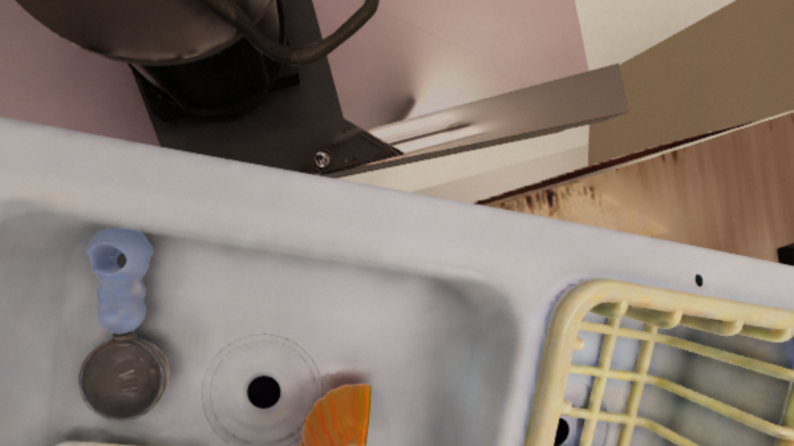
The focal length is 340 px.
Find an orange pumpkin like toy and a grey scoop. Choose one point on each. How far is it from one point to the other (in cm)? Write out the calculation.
Orange pumpkin like toy: at (337, 433), depth ≈ 14.8 cm
Grey scoop: at (109, 388), depth ≈ 16.7 cm
Offset across the image ≈ 11.3 cm
Depth offset = 16.7 - 14.8 = 1.9 cm
Distance = sqrt(offset across the image^2 + depth offset^2) = sqrt(11.3^2 + 1.9^2) = 11.5 cm
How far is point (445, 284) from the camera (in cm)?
18.4
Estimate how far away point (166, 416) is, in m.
0.181
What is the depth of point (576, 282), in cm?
13.6
